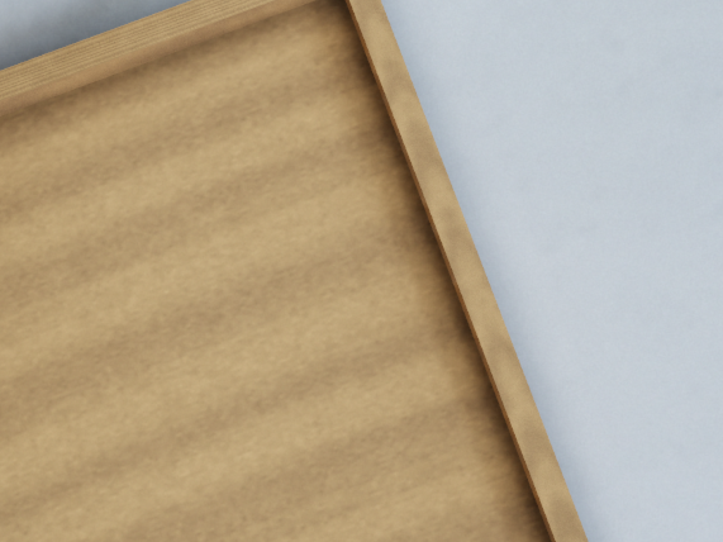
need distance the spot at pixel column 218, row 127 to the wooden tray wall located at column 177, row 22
32 mm
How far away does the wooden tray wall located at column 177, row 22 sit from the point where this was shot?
816 mm
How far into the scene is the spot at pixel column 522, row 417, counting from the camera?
800 mm
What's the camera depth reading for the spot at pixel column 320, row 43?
832 mm
